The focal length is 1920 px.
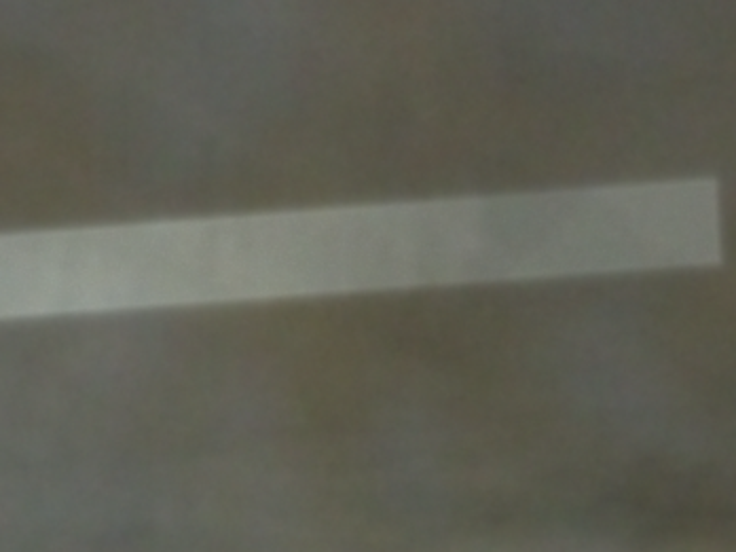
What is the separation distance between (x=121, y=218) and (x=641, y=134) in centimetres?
3.4

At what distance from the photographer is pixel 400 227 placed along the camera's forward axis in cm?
12.4

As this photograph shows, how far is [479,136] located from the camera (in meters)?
0.121

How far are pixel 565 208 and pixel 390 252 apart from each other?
12 millimetres

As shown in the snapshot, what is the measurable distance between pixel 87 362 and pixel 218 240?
13mm

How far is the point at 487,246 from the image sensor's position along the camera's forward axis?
4.90 inches

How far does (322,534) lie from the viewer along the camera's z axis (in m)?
0.137

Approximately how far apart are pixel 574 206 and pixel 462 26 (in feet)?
0.046

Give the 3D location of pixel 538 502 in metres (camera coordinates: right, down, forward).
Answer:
(0.012, 0.016, 0.134)

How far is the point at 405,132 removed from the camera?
12.1 centimetres

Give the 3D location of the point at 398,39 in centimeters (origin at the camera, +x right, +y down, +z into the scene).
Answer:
(0.2, -1.5, 11.8)

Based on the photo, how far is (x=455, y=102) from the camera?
0.120 metres

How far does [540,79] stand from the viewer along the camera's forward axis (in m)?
0.119

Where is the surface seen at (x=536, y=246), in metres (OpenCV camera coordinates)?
(0.011, -0.002, 0.124)

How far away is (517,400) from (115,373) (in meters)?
0.027

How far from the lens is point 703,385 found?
5.04 inches

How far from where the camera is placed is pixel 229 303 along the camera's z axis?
0.421ft
